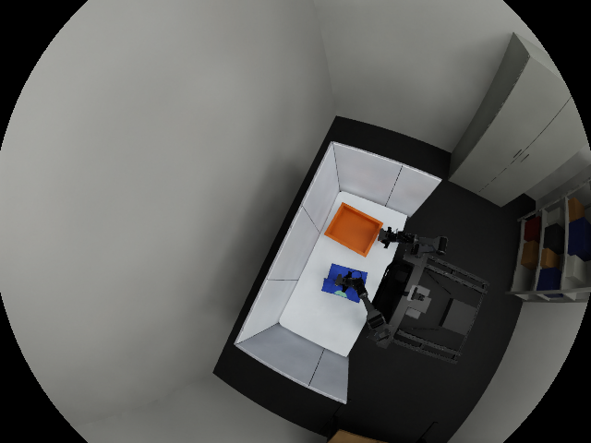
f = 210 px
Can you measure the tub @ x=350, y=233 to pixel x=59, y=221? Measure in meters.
1.75 m
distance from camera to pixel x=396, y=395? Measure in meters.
1.59 m
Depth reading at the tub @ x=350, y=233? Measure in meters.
1.55 m
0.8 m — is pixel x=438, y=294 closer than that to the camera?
no
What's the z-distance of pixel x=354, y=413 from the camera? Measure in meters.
1.64 m
